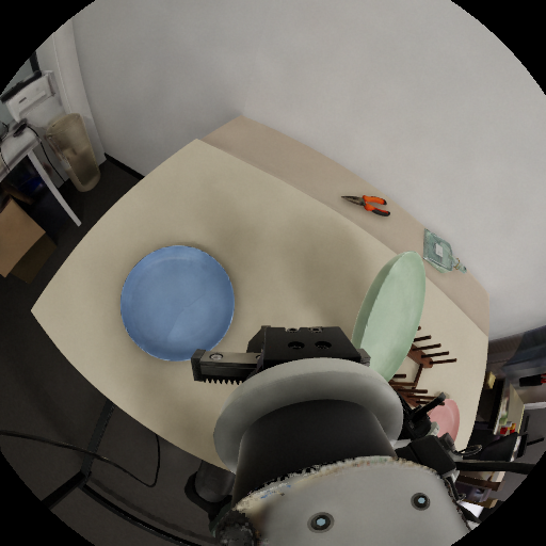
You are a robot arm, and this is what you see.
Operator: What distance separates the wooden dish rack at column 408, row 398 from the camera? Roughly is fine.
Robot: 37 centimetres
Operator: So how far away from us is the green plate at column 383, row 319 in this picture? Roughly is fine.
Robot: 26 centimetres
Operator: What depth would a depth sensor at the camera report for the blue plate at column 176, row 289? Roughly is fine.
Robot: 36 centimetres
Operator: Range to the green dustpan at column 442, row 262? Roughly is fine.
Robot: 54 centimetres
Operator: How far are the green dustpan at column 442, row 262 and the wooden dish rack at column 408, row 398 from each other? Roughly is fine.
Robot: 40 centimetres
